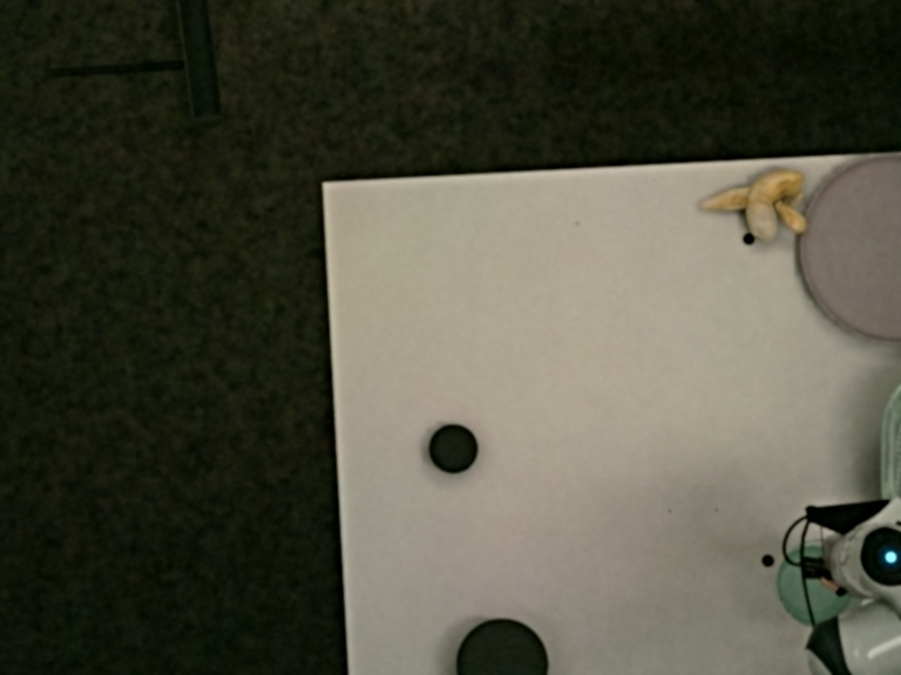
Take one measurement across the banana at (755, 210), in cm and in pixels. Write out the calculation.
Actual size ≈ 7.7 cm
Edges: (750, 187), (762, 242)
Apparent size = √((762 - 750)² + (242 - 187)²) = 56 px
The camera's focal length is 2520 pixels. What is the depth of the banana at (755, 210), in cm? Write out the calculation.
Depth = focal length · actual size / apparent size = 2520 · 7.7 / 56 = 346.5 cm
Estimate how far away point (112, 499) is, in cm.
417.7
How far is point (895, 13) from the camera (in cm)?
428.5
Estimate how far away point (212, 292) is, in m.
4.220
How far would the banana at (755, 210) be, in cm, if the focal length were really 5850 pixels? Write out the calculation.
Depth = focal length · actual size / apparent size = 5850 · 7.7 / 56 = 804.4 cm
